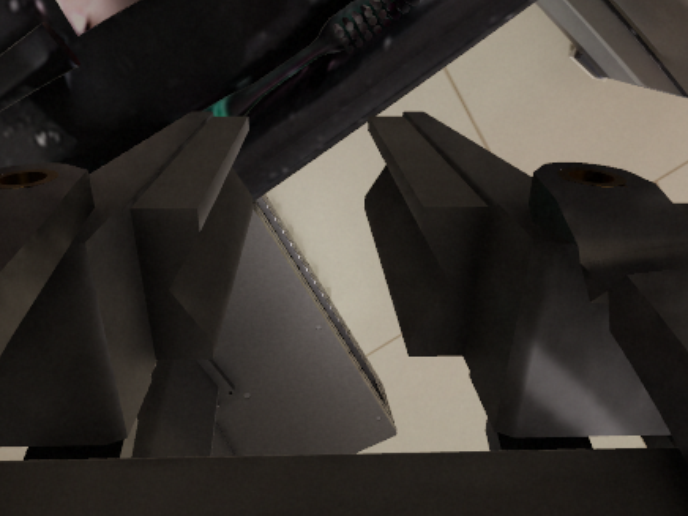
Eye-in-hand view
Depth estimate for the surface at (x=340, y=286), please. Answer: 1.276 m
Estimate how far from the lens the surface at (x=30, y=65) is. Answer: 0.165 m
Under 2 m from the camera, the surface at (x=347, y=395)? Answer: yes
